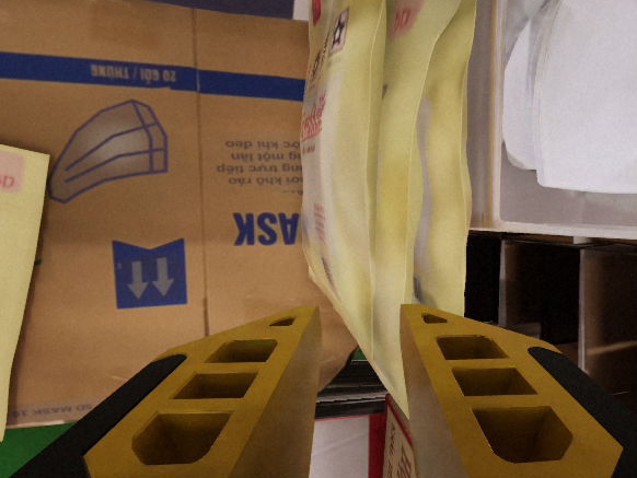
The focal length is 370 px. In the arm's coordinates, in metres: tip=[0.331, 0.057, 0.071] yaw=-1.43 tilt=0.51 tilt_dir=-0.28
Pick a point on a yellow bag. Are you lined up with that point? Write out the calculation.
Yellow bag: at (346, 272)
Going straight down, the gripper lands at: (316, 256)
Error right in the picture ~ 0.010 m
Error up in the picture ~ 0.000 m
Picture right, in the arm's axes = (cos(yaw), sin(yaw)) = (cos(-1.43), sin(-1.43)) = (0.140, -0.990)
Picture up, in the arm's axes = (-sin(yaw), cos(yaw)) = (0.990, 0.140)
Move = error right * picture right + error up * picture up = 0.010 * (0.140, -0.990) + 0.000 * (0.990, 0.140) = (0.001, -0.010) m
New position = tip + move = (0.331, 0.057) + (0.001, -0.010) = (0.332, 0.047) m
Distance to move = sqrt(0.001**2 + (-0.010)**2) = 0.010 m
Lined up (within 0.02 m)? 0.010 < 0.02, so yes
